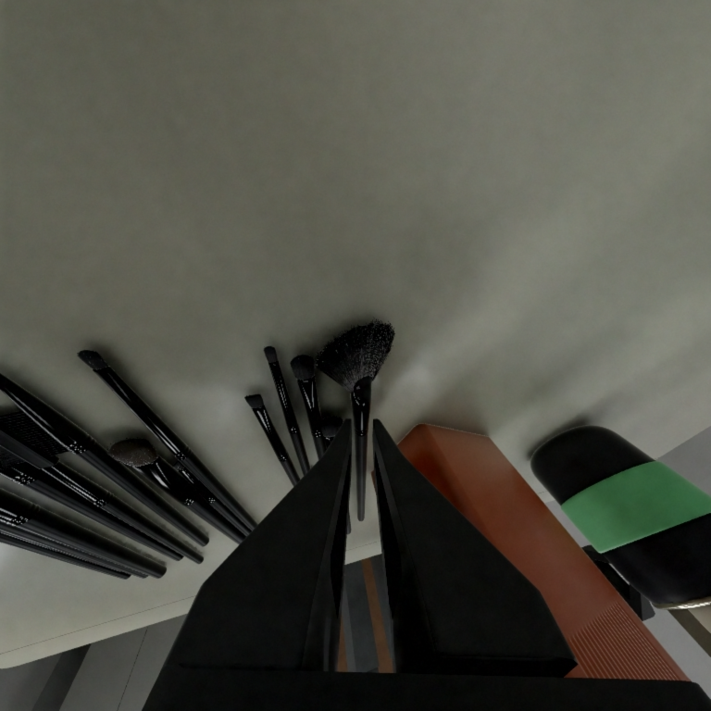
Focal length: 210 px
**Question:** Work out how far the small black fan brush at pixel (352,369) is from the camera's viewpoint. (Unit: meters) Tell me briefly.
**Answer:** About 0.085 metres.

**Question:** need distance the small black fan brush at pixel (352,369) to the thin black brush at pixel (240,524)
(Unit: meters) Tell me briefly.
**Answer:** Straight line: 0.157 metres.

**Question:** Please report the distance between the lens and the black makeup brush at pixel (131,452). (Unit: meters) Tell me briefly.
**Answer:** Approximately 0.085 metres.

